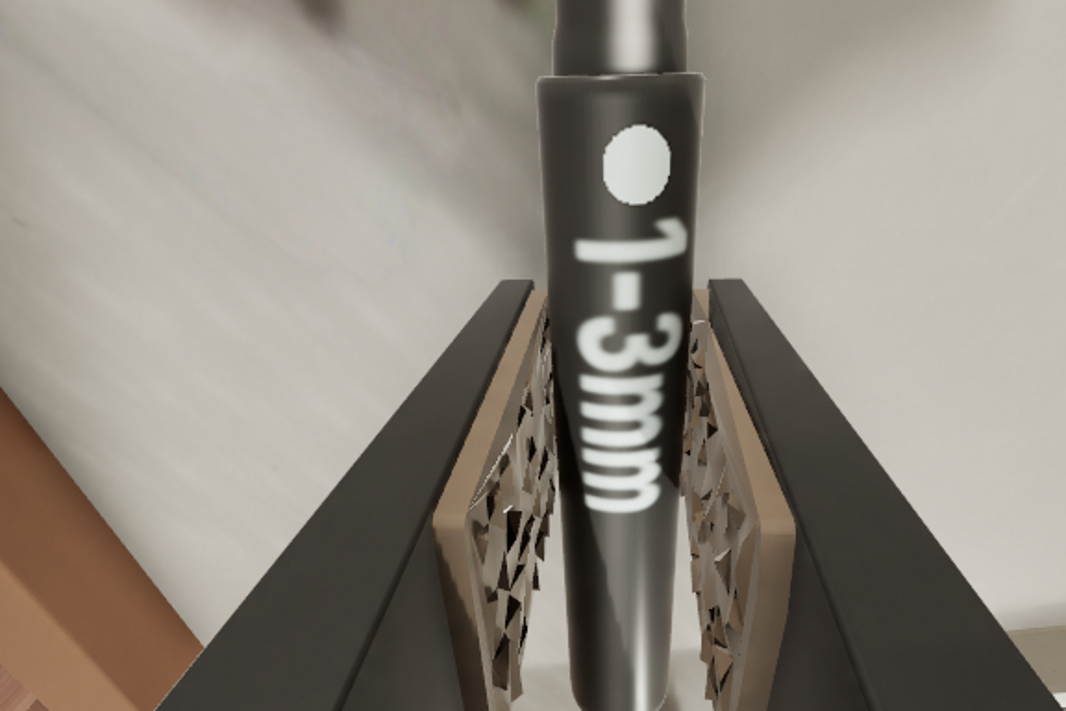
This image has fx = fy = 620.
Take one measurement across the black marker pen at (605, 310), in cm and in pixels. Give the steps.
True size ~ 1.5 cm
Opposite edges: (547, 310), (691, 310)
Apparent size = 691 - 547 = 144 px
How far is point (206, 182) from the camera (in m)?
0.093
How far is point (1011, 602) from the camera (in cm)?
12.9
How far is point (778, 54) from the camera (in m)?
0.082
